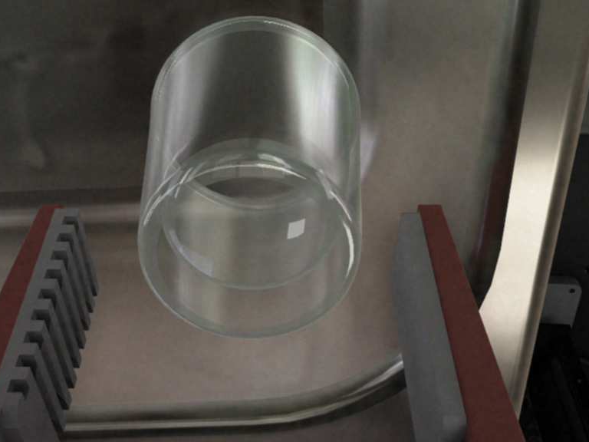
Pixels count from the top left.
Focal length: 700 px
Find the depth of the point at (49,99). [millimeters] 171 mm.
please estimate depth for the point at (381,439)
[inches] 5.9 in.
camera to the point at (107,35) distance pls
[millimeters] 163 mm.
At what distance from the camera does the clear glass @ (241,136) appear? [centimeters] 11.9 cm.
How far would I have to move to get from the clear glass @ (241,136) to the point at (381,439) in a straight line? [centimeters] 7.5 cm.
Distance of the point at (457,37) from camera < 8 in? Yes.
